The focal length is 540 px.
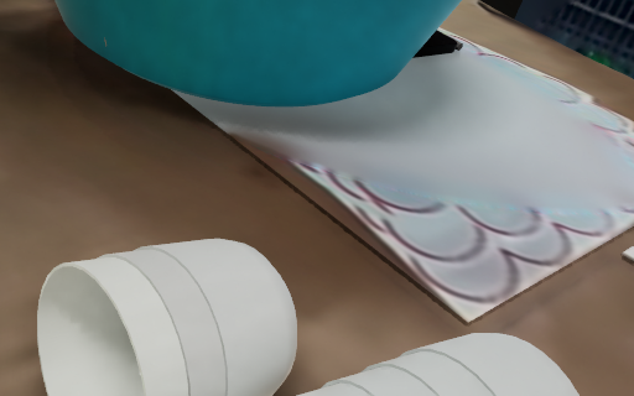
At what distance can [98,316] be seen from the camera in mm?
132

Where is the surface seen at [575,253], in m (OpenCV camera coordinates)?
(0.108, 0.023, 0.226)

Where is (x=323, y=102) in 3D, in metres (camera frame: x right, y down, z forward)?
(0.003, -0.047, 0.264)

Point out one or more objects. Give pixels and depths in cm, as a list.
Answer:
- white cup [209, 363]: 10.4 cm

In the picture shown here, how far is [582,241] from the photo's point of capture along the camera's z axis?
0.769 feet

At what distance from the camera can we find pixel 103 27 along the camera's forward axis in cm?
23.7

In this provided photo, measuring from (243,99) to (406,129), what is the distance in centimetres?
8.8

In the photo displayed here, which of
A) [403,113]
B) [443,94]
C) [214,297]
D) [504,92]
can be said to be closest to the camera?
[214,297]

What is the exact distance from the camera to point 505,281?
201 millimetres

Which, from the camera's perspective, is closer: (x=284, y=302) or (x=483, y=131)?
(x=284, y=302)

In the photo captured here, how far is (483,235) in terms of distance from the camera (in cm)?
22.1

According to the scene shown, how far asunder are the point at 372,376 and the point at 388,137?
0.18 meters

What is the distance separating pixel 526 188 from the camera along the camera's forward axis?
26.1 centimetres

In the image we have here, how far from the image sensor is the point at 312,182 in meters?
0.22

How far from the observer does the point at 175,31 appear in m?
0.22

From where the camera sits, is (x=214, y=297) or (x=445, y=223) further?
(x=445, y=223)

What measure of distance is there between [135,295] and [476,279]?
0.14 metres

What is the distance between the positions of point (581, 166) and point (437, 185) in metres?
0.10
